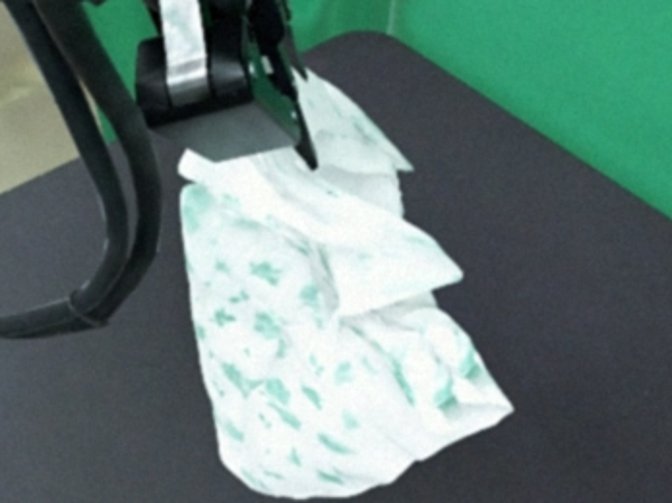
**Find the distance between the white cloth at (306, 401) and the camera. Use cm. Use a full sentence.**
The distance from the camera to the white cloth at (306, 401) comes out to 31.2 cm.

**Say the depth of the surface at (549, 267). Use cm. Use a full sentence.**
The camera sees the surface at (549, 267) at a depth of 63.0 cm.

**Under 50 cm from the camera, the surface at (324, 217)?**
yes

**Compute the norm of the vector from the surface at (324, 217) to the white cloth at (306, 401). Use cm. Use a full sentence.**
The Euclidean distance from the surface at (324, 217) to the white cloth at (306, 401) measures 9.7 cm.

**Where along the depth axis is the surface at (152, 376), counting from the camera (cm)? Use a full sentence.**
The distance from the camera to the surface at (152, 376) comes out to 54.9 cm.

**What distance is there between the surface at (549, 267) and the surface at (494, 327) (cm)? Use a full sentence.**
The distance of the surface at (549, 267) from the surface at (494, 327) is about 7.9 cm.

